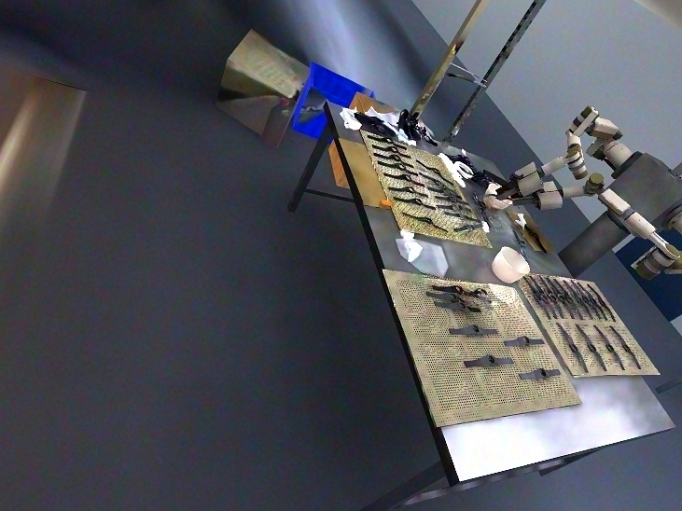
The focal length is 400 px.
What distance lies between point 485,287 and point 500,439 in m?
0.575

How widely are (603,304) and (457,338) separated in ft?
3.455

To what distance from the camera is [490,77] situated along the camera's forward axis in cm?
194.3

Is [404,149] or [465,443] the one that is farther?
[404,149]

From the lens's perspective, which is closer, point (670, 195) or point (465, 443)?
point (465, 443)

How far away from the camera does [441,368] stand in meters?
1.084

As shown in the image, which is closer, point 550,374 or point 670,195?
point 550,374

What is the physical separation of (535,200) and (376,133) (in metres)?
0.799

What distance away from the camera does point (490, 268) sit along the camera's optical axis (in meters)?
1.559

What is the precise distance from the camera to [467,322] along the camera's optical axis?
1.263 meters

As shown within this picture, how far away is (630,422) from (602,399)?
0.122 metres

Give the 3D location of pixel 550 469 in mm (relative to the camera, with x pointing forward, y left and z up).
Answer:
(1749, -964, -989)

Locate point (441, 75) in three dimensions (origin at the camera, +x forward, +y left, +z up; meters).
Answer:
(1.890, -0.480, 0.861)

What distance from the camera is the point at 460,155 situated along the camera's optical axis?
216.8 cm

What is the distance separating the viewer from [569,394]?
1.234 metres

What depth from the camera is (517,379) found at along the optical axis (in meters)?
1.178

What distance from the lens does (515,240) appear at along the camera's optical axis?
1.825 metres

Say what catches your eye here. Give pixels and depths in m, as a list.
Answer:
- beige perforated mat (463, 399): 1.051 m
- translucent plastic sheet (430, 256): 1.428 m
- yellowish perforated mat (477, 238): 1.672 m
- cardboard sheet (352, 149): 1.700 m
